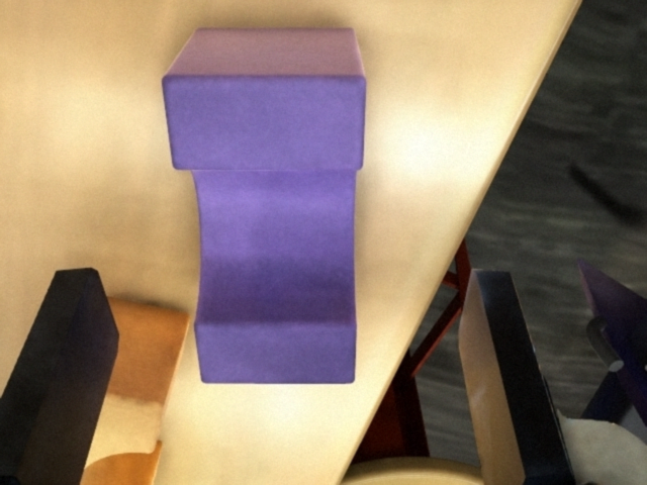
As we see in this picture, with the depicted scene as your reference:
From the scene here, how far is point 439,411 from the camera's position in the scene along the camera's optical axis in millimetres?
1641

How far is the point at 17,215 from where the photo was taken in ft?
0.579

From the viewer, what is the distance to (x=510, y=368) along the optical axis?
3.63 inches

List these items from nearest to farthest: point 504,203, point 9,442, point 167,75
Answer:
point 9,442 < point 167,75 < point 504,203

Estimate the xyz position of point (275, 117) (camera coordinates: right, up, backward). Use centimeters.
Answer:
(-0.9, 2.3, -12.1)

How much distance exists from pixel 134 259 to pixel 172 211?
2.0 centimetres

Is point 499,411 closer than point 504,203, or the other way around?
point 499,411

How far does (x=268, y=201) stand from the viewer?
0.499ft

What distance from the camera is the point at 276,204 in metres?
0.153

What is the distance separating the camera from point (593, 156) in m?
1.291

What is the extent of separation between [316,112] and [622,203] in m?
1.377

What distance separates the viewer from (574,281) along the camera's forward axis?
1.444 meters

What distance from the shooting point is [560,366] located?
1570 mm

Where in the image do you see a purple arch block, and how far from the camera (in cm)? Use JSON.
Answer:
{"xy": [293, 91], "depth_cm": 11.8}

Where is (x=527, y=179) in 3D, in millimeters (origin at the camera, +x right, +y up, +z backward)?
(414, 129, -1315)

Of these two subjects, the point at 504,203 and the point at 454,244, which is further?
the point at 504,203

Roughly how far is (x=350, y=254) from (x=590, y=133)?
4.084 feet

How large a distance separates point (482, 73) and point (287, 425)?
0.429ft
